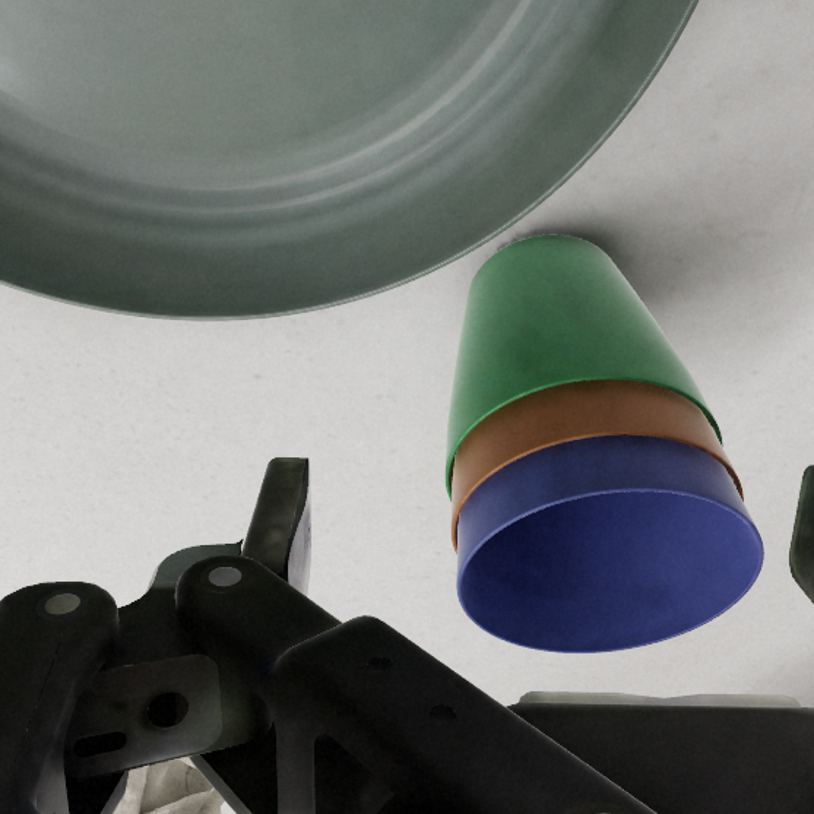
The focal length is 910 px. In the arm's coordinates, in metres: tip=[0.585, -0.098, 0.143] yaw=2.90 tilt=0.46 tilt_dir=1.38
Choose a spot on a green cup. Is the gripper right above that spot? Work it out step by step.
Green cup: at (523, 306)
Going straight down, the gripper lands at: (481, 153)
Offset right in the image ~ 0.014 m
Offset up in the image ~ -0.035 m
Image right, in the arm's axes = (cos(yaw), sin(yaw)) = (cos(2.90), sin(2.90)) = (-0.971, 0.239)
Image up, in the arm's axes = (-sin(yaw), cos(yaw)) = (-0.239, -0.971)
Move = offset right * image right + offset up * image up = 0.014 * (-0.971, 0.239) + (-0.035) * (-0.239, -0.971) = (-0.005, 0.037) m
Goal = tip + move = (0.585, -0.098) + (-0.005, 0.037) = (0.580, -0.061) m
Distance to move = sqrt((-0.005)**2 + 0.037**2) = 0.037 m
Lined up (within 0.02 m)? 0.037 >= 0.02, so no
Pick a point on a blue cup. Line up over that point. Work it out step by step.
Blue cup: at (680, 538)
Going straight down, the gripper lands at: (481, 153)
Offset right in the image ~ 0.059 m
Offset up in the image ~ -0.083 m
Image right, in the arm's axes = (cos(yaw), sin(yaw)) = (cos(2.90), sin(2.90)) = (-0.971, 0.239)
Image up, in the arm's axes = (-sin(yaw), cos(yaw)) = (-0.239, -0.971)
Move = offset right * image right + offset up * image up = 0.059 * (-0.971, 0.239) + (-0.083) * (-0.239, -0.971) = (-0.037, 0.095) m
Goal = tip + move = (0.585, -0.098) + (-0.037, 0.095) = (0.548, -0.003) m
Distance to move = sqrt((-0.037)**2 + 0.095**2) = 0.102 m
Lined up already (within 0.02 m)? 0.102 >= 0.02, so no
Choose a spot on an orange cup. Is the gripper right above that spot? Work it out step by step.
Orange cup: at (477, 453)
Going straight down, the gripper lands at: (481, 153)
Offset right in the image ~ -0.003 m
Offset up in the image ~ -0.046 m
Image right, in the arm's axes = (cos(yaw), sin(yaw)) = (cos(2.90), sin(2.90)) = (-0.971, 0.239)
Image up, in the arm's axes = (-sin(yaw), cos(yaw)) = (-0.239, -0.971)
Move = offset right * image right + offset up * image up = -0.003 * (-0.971, 0.239) + (-0.046) * (-0.239, -0.971) = (0.014, 0.044) m
Goal = tip + move = (0.585, -0.098) + (0.014, 0.044) = (0.599, -0.054) m
Distance to move = sqrt(0.014**2 + 0.044**2) = 0.046 m
Lined up (within 0.02 m)? 0.046 >= 0.02, so no
